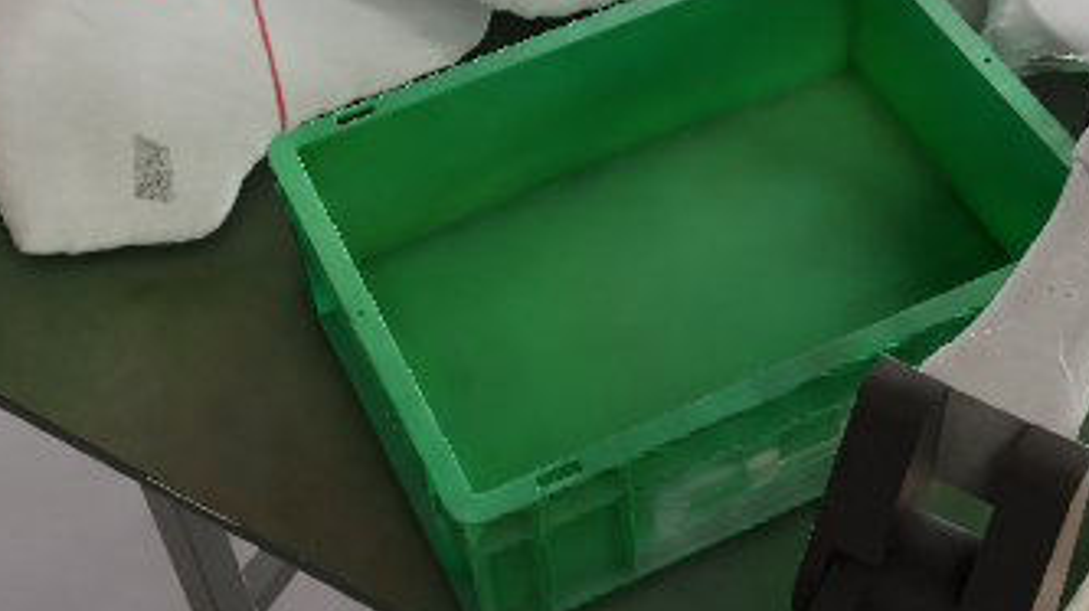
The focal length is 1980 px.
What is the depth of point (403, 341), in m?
1.170
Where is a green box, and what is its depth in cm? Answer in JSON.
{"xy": [528, 230], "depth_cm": 122.0}
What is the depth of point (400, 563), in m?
1.074
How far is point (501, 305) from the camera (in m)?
1.182
